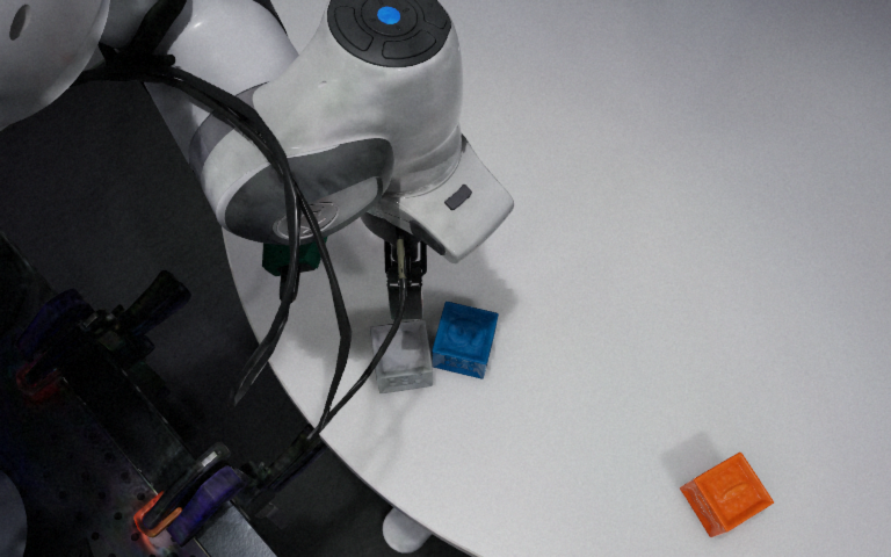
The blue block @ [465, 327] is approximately 5.5 centimeters in width.
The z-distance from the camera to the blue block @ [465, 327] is 87.2 centimeters.
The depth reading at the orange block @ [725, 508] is 81.4 centimeters.
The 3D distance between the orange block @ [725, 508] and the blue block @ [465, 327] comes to 29.0 centimeters.
